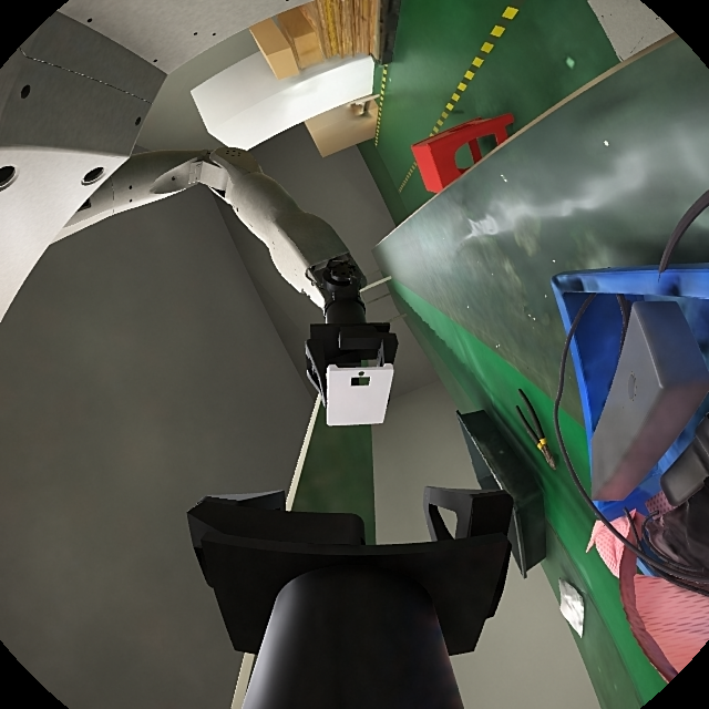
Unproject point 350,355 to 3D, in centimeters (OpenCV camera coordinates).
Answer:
(-0.5, 0.1, 42.0)

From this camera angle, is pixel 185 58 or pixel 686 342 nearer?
pixel 686 342

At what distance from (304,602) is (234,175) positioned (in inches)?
26.61

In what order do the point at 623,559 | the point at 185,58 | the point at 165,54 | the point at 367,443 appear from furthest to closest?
the point at 367,443
the point at 185,58
the point at 165,54
the point at 623,559

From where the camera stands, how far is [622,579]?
0.100 meters

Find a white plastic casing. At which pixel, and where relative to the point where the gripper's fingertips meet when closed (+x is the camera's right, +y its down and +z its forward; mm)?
(341,392), offset (-13, -52, 146)

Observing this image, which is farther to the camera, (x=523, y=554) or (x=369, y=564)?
(x=523, y=554)

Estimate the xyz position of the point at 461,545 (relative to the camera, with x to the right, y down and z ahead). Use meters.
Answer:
(0.034, 0.061, 0.084)

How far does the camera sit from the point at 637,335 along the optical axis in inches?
3.69

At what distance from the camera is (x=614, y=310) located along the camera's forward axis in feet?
0.514

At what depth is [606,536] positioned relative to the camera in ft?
0.471

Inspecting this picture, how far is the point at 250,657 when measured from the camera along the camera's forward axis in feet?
0.680

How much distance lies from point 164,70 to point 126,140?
8.1 centimetres

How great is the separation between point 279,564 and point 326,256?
0.454 meters

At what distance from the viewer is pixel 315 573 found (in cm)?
8.1

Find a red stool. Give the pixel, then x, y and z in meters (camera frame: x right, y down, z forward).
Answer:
[441,145], at (0.379, -0.910, 1.122)

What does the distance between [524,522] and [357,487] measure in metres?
0.441

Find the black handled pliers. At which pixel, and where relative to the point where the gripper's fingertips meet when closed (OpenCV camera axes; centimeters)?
(534,437), offset (32.7, 5.8, 30.8)

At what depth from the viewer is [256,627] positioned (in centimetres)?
8.4

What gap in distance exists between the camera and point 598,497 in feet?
0.465
